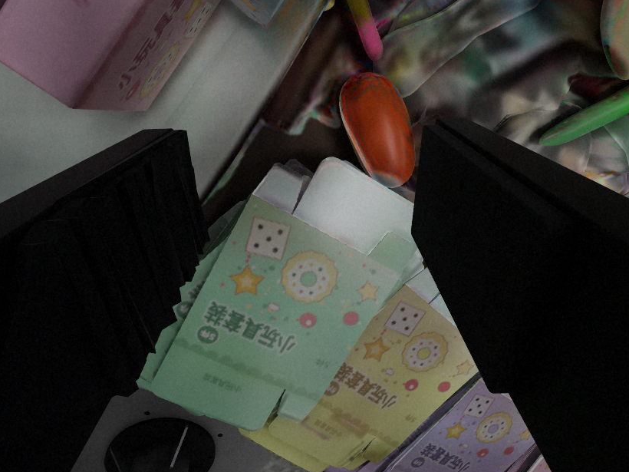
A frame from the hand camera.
The real-world distance between the pink box at (93, 21) and the orange trinket at (391, 143) is approximately 11.8 cm.
The Euclidean distance from the mint green box at (261, 348) to the flat lilac cardboard box at (476, 418) measures 16.2 cm.
From the look of it, the flat lilac cardboard box at (476, 418) is 23.5 cm from the camera.
Measured from the camera, the long green toy at (597, 115) is 15.5 cm away.
Looking at the pink box at (93, 21) and the mint green box at (261, 348), the one further back is the mint green box.
The spot at pixel (355, 93) lies at roughly 15.8 cm from the camera.
